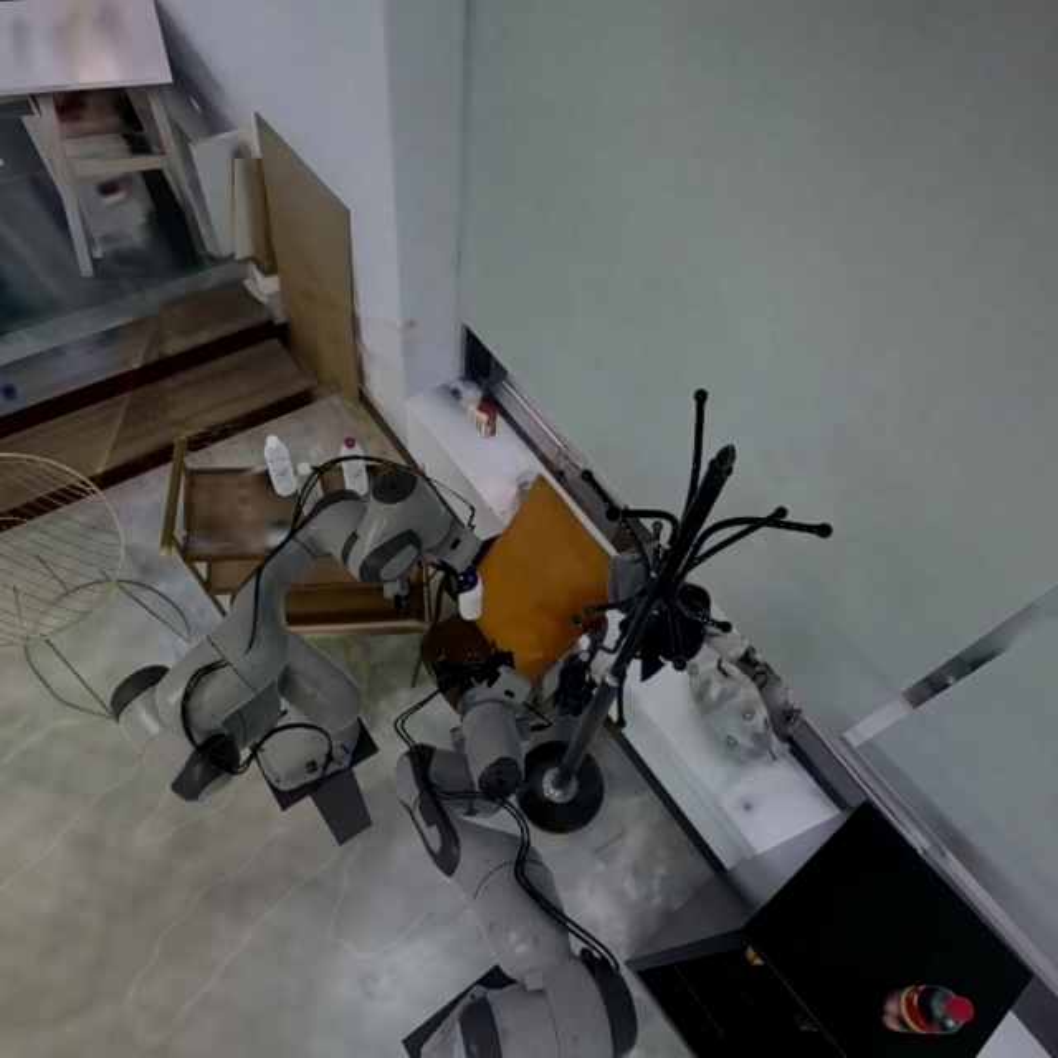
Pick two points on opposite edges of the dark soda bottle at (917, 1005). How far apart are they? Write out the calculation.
Actual span ≈ 7.1 cm
Edge pixels: (917, 987), (917, 1033)
Span in pixels = 1033 − 987 = 46 px
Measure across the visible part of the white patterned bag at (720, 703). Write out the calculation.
Actual span ≈ 18.9 cm
Edge pixels: (696, 706), (761, 699)
Span in pixels = √((761 − 696)² + (706 − 699)²) = 65 px
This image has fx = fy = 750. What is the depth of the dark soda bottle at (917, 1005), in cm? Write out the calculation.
Distance = focal length × actual span / span in pixels = 750 × 7.1 / 46 = 115.8 cm
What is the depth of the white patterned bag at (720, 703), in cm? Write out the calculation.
Distance = focal length × actual span / span in pixels = 750 × 18.9 / 65 = 218.1 cm
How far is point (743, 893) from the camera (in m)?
1.647
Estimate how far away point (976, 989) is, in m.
1.319
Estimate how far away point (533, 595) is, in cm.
212.3
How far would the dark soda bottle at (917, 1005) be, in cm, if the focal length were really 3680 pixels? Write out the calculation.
Distance = focal length × actual span / span in pixels = 3680 × 7.1 / 46 = 568.0 cm
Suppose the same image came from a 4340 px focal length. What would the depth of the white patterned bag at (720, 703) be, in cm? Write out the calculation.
Distance = focal length × actual span / span in pixels = 4340 × 18.9 / 65 = 1261.9 cm
